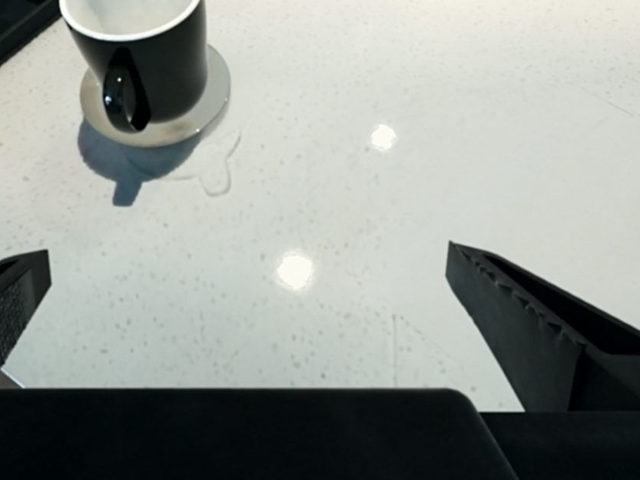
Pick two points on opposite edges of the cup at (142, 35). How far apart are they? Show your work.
Physical size ≈ 8.1 cm
Edges: (83, 57), (206, 12)
Size in pixels = √((206 − 83)² + (57 − 12)²) = 131 px
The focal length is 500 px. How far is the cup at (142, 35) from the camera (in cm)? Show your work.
Distance from the camera = focal length × physical size ÷ size in pixels = 500 × 8.1 ÷ 131 = 30.9 cm
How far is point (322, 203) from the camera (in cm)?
33.9
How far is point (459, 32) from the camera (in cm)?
41.9
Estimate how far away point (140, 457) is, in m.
0.031
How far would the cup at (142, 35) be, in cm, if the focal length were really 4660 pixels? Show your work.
Distance from the camera = focal length × physical size ÷ size in pixels = 4660 × 8.1 ÷ 131 = 288.1 cm
